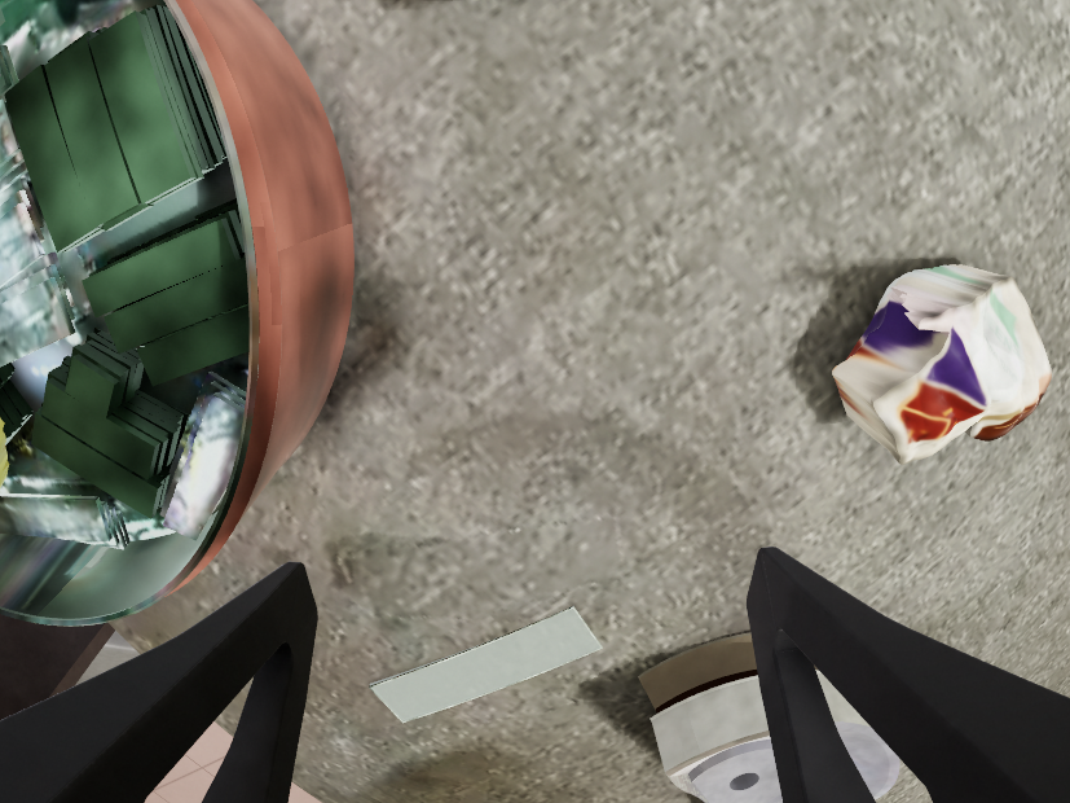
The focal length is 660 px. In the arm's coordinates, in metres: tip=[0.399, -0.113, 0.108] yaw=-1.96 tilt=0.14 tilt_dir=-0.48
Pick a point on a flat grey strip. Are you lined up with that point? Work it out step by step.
Flat grey strip: pixel (426, 694)
Where the gripper would land: (525, 382)
Gap right in the picture ≈ -0.043 m
Gap up in the picture ≈ -0.138 m
Picture right, in the arm's axes = (cos(yaw), sin(yaw)) = (cos(-1.96), sin(-1.96)) = (-0.379, -0.925)
Picture up, in the arm's axes = (-sin(yaw), cos(yaw)) = (0.925, -0.379)
Move = gap right × picture right + gap up × picture up = -0.043 × (-0.379, -0.925) + (-0.138) × (0.925, -0.379) = (-0.111, 0.092) m
New position = tip + move = (0.399, -0.113) + (-0.111, 0.092) = (0.288, -0.021) m
Length of the move = √((-0.111)² + 0.092²) = 0.144 m
Lined up (within 0.02 m)? 0.144 ≥ 0.02, so no
